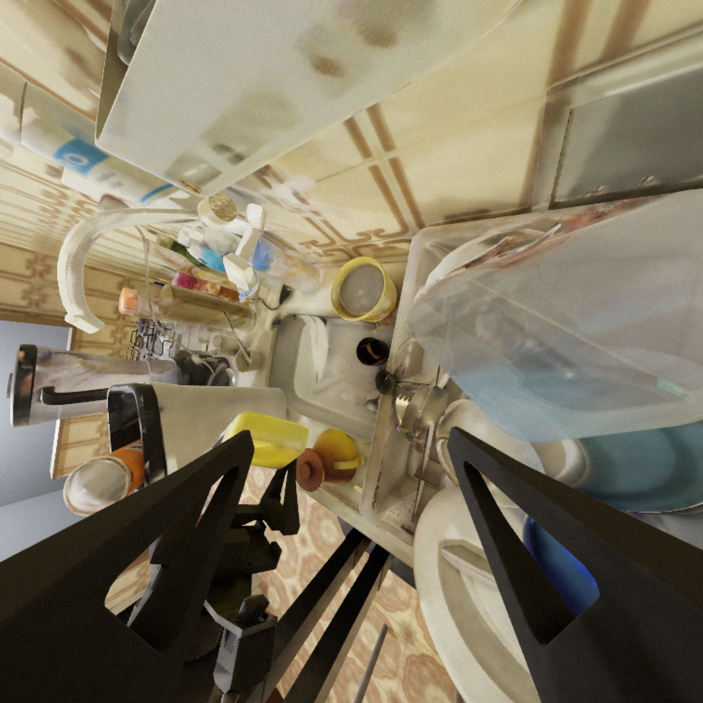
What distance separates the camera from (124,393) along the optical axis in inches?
16.25

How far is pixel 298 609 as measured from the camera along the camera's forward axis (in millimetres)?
495

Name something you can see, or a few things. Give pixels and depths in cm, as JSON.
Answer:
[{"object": "utensil", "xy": [430, 413], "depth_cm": 26.9}, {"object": "yellow cup", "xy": [354, 290], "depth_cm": 40.4}]

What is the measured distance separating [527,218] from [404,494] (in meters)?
0.410

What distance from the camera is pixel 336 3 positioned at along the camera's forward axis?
0.222 ft

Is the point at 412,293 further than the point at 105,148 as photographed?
Yes

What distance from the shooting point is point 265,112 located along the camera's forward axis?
103 mm

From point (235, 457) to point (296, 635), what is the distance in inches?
27.94

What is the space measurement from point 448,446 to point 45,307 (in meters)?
1.874

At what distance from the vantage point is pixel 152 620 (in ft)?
0.199

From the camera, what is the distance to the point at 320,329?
2.297ft

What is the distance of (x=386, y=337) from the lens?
1.884ft

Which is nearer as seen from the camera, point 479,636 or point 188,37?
point 188,37

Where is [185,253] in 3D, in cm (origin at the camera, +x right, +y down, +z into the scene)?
(-40.9, -23.6, 51.8)

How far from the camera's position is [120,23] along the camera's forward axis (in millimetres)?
145

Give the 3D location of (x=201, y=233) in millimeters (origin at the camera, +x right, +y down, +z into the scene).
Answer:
(-286, -221, 404)

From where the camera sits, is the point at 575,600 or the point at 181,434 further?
the point at 181,434

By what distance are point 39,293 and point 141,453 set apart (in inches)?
58.44
